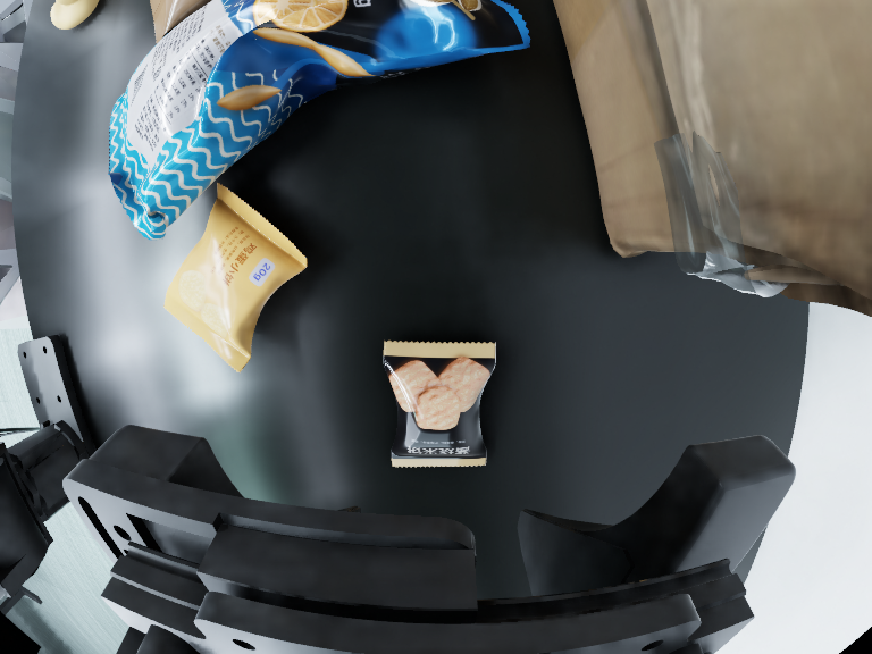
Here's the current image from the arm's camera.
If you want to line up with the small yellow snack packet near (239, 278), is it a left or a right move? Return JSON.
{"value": "left"}
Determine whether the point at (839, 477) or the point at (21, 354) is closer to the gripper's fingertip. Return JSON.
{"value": "point at (839, 477)"}
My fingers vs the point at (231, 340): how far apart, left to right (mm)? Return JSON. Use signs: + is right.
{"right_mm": -102}
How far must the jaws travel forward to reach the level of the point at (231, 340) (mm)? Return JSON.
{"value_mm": 47}
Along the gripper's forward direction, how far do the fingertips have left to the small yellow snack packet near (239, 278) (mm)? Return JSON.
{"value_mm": 53}
